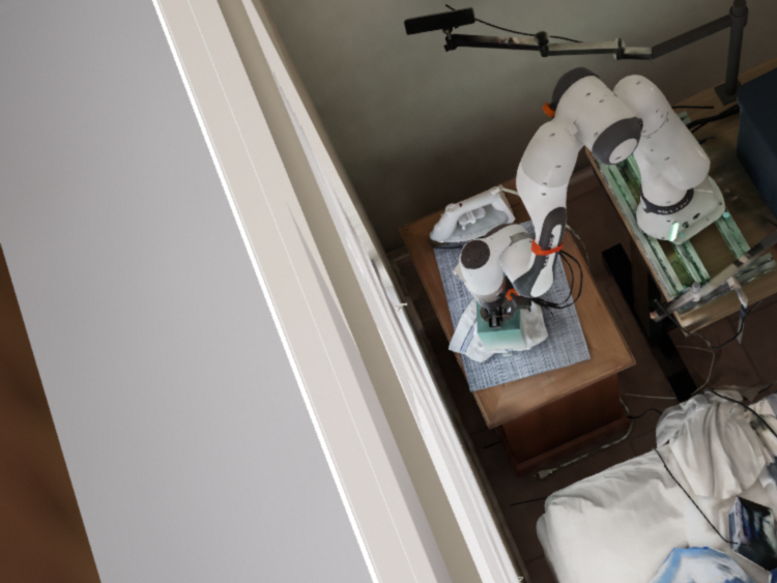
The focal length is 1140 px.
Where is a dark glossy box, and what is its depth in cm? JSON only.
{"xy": [753, 529], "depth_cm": 272.7}
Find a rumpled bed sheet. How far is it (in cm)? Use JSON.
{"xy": [731, 449], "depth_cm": 283.9}
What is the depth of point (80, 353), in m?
1.523
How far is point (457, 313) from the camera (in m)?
3.068
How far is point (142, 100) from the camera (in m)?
1.635
